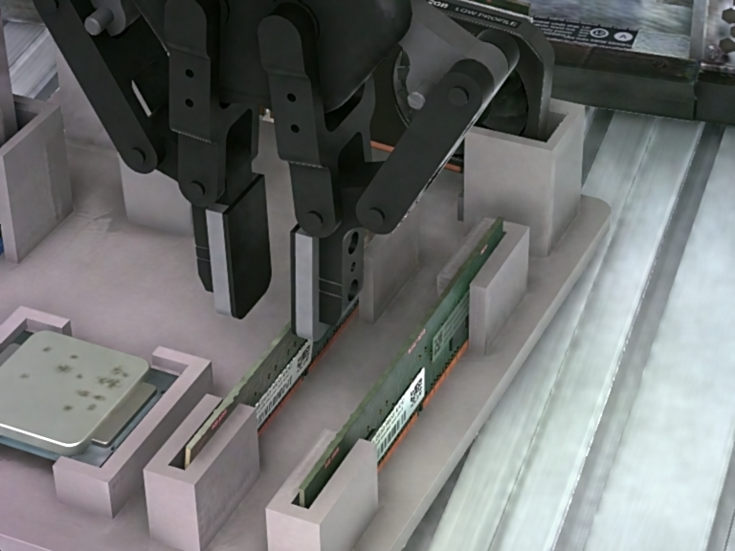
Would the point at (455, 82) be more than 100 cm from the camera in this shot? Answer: No.
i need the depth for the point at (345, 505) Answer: Around 53.2 cm.
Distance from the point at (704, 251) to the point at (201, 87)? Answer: Around 21.0 cm.
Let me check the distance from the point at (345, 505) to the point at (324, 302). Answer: Around 6.2 cm.
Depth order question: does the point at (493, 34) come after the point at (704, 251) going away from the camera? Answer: No.
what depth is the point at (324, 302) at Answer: Around 56.6 cm.
